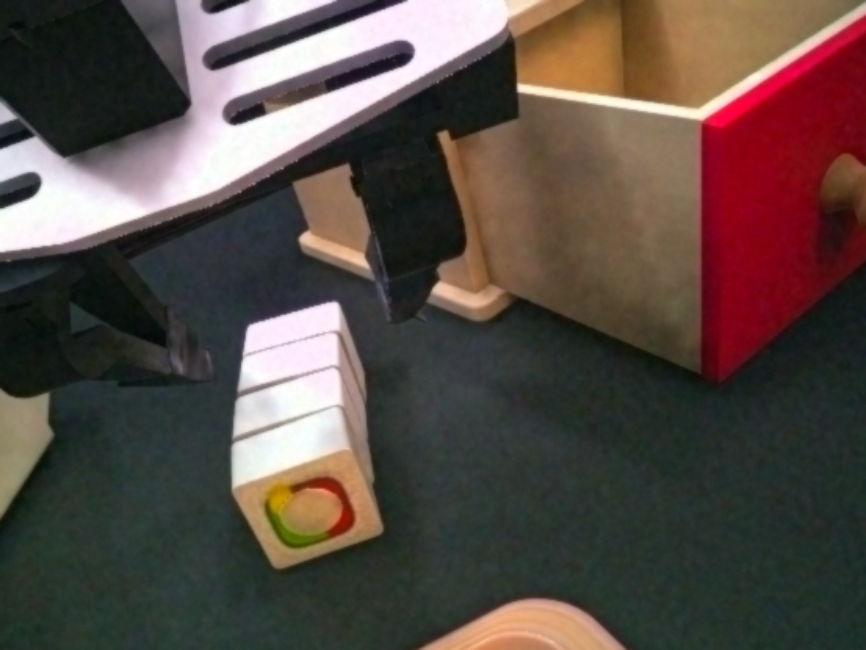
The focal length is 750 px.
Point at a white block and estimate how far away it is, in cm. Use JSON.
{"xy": [252, 409], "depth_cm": 24.4}
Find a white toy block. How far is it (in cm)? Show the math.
Position in the image: (293, 506)
Endpoints: (280, 427), (325, 554)
Apparent size = sqrt((325 - 280)^2 + (554 - 427)^2) = 135 px
Physical size: about 4.2 cm
Distance from the camera = focal length * physical size / apparent size = 750 * 4.2 / 135 = 23.3 cm
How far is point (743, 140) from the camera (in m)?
0.196
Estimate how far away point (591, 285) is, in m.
0.265
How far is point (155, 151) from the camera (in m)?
0.142
